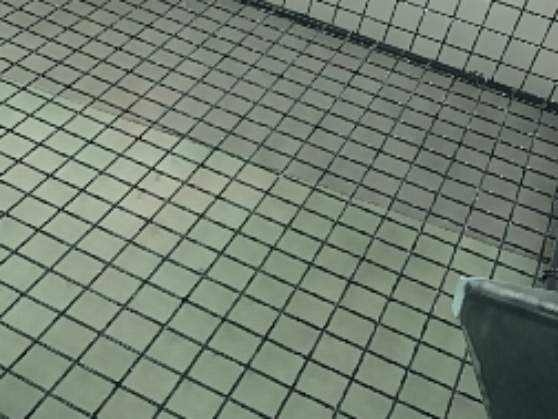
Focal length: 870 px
point x=344, y=193 distance from viewpoint:
31.9cm.
range to point x=218, y=267:
27.2cm.
point x=114, y=227/point x=224, y=12 farther from lens:
Point x=224, y=12.
point x=253, y=187 distance from viewpoint:
30.2cm.
estimated depth of point x=49, y=295:
24.5cm.
